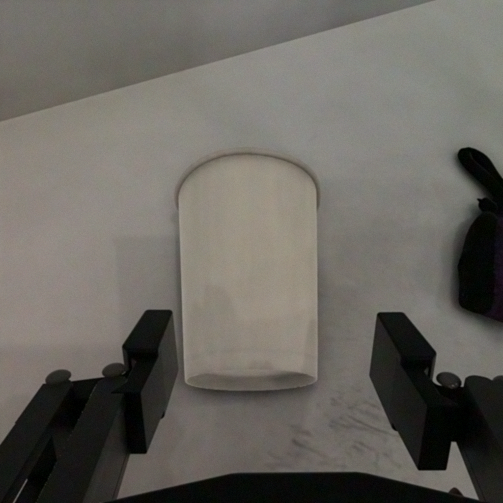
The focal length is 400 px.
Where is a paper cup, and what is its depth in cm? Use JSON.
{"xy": [250, 304], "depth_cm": 13.7}
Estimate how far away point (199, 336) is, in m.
0.140
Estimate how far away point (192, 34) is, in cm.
29.5
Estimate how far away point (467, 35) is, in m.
0.365
